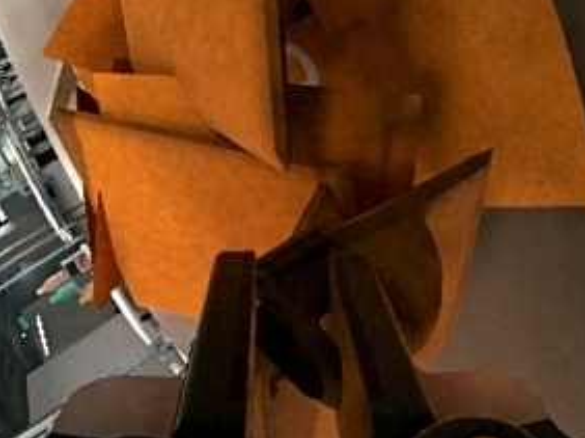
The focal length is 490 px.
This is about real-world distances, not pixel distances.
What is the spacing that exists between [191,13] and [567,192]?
0.12 m

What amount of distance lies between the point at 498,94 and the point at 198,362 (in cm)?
12.3

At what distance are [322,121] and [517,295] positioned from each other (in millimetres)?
144

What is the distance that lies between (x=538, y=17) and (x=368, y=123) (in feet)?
0.20

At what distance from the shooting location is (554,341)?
0.637ft

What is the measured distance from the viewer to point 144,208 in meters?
0.14

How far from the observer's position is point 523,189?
147mm

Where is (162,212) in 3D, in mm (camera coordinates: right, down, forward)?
(-37, -2, 135)

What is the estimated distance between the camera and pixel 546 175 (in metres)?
0.14

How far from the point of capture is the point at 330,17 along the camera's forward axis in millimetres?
153

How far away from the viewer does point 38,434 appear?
46.91 inches

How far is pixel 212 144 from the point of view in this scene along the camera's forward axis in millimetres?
115

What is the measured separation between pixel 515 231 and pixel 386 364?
156 millimetres

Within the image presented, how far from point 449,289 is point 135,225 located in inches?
3.61

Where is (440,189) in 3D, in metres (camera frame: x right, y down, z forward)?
(0.026, -0.005, 0.083)

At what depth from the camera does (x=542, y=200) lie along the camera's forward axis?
145mm

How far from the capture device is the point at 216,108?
106 mm

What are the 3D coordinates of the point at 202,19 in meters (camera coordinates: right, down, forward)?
(-0.019, -0.041, 0.095)
